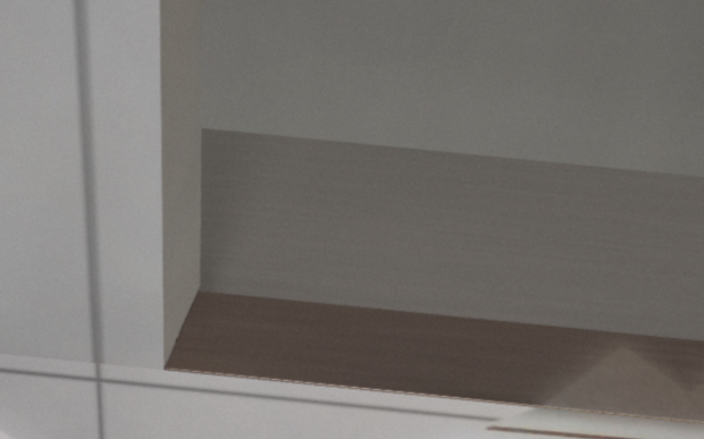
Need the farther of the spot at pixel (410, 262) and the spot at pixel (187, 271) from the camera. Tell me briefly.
It would be the spot at pixel (410, 262).
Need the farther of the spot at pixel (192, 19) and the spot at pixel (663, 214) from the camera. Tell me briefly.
It would be the spot at pixel (663, 214).
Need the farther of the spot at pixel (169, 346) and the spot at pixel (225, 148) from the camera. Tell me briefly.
It would be the spot at pixel (225, 148).
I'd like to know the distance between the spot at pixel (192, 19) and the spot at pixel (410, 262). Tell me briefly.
Somewhere around 39.2 centimeters.
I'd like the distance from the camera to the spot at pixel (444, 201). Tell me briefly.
The depth is 104.0 centimeters.
